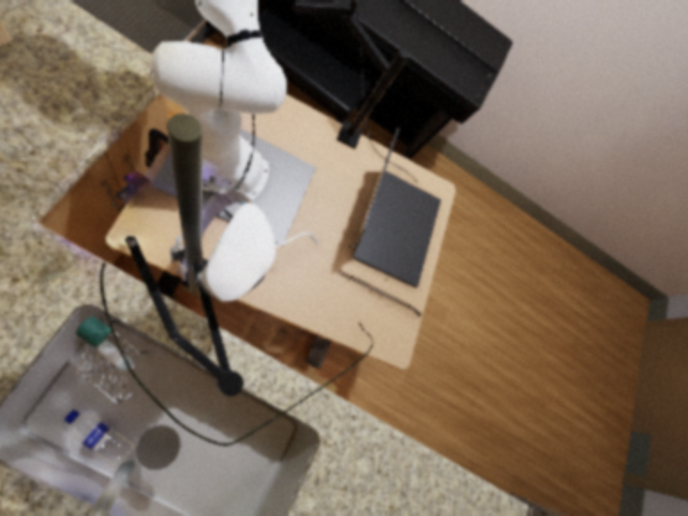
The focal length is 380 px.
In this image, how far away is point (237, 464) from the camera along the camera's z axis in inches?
41.45

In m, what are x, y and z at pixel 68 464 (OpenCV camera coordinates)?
(-0.671, 0.504, 0.882)

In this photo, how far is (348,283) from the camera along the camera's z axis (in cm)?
112.0

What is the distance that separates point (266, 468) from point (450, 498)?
50.7cm

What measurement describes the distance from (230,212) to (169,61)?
1.414 feet

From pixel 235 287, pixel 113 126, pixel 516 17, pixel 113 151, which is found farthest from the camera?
pixel 516 17

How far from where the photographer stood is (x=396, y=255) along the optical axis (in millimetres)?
1186

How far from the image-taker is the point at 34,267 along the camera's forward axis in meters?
0.81

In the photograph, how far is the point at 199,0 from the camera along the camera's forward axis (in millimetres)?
656

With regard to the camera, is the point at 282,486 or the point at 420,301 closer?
the point at 282,486

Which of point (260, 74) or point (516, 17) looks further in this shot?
point (516, 17)

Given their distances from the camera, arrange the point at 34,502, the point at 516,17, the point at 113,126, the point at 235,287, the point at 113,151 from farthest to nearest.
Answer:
the point at 516,17, the point at 113,151, the point at 113,126, the point at 34,502, the point at 235,287

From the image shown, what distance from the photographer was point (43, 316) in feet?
2.61

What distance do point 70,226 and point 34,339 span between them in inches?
15.58

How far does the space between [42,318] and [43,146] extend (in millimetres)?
422

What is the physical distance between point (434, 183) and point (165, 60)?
926 millimetres

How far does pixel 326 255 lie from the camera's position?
111.8cm

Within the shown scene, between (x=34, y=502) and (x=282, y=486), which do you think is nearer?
(x=34, y=502)

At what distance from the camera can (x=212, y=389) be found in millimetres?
1078

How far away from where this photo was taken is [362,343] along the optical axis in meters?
1.09

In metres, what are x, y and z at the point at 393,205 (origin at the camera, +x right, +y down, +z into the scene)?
(0.152, -0.169, 1.230)

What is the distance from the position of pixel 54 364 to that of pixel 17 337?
17.0cm

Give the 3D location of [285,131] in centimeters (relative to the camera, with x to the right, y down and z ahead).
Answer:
(-18.5, -39.3, 117.6)
